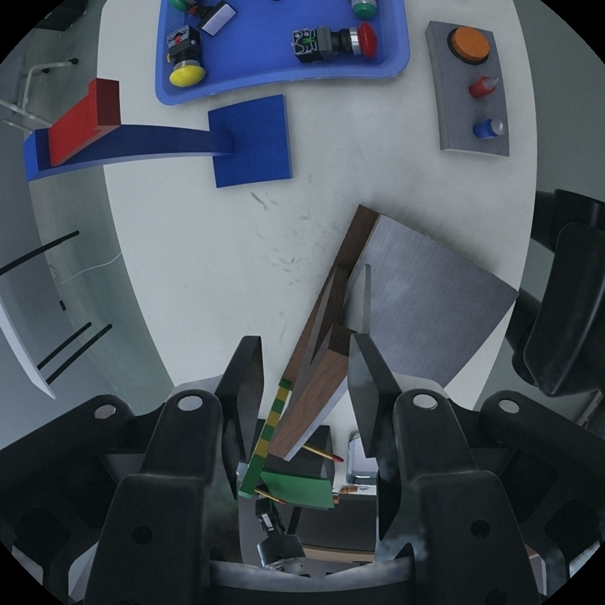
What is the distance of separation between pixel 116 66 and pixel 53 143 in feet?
1.182

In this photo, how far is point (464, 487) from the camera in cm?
2.2

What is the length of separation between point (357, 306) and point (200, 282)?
270 millimetres

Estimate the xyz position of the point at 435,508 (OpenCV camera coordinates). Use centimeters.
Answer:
(1.5, 2.2, 2.0)

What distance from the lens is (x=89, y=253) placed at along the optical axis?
1351 mm

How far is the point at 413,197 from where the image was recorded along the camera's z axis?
0.252 m

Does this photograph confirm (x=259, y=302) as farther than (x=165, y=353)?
No

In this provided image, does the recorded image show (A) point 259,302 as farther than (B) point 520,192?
Yes

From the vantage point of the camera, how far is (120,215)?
33.7cm

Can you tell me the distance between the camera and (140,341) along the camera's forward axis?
161.7 cm

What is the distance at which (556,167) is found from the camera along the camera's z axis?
0.624 metres

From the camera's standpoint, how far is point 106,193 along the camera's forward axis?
111.5 centimetres

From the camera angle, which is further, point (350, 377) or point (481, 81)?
point (481, 81)

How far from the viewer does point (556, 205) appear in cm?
26.1

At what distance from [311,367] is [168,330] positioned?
0.380 m

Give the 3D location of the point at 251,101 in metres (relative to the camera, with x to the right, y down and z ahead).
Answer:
(-0.054, -0.214, 0.223)

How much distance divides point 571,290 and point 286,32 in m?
0.475
